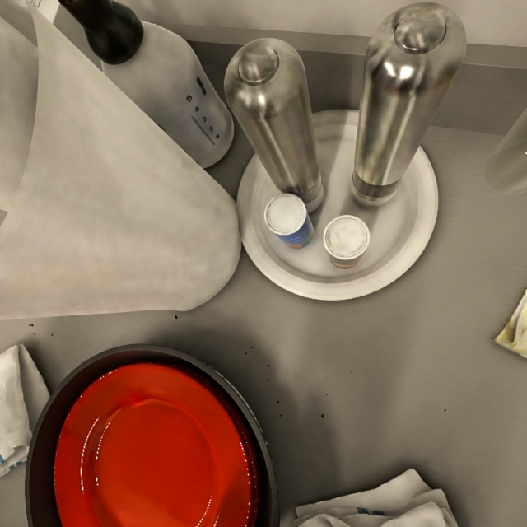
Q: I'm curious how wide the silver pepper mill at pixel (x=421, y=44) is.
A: 2.0 inches
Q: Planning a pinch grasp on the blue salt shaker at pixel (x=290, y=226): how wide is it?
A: 1.5 inches
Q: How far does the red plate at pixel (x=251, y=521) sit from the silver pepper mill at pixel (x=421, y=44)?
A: 16.9 inches
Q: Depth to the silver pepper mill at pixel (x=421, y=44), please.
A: 5.8 inches
